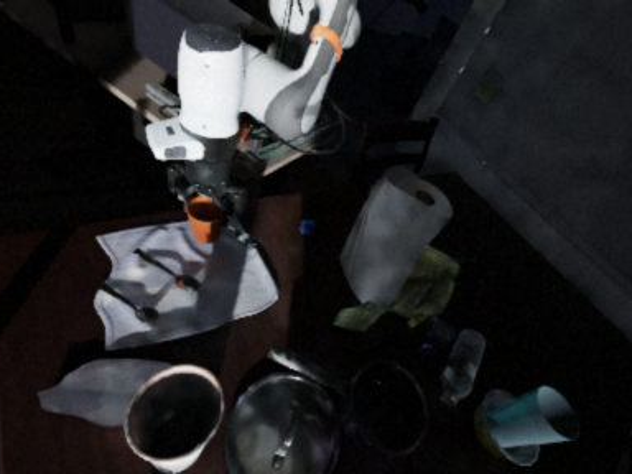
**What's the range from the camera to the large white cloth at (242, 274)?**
71.1 cm

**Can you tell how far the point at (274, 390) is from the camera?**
56.6 cm

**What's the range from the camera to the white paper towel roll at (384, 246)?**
63.1 cm

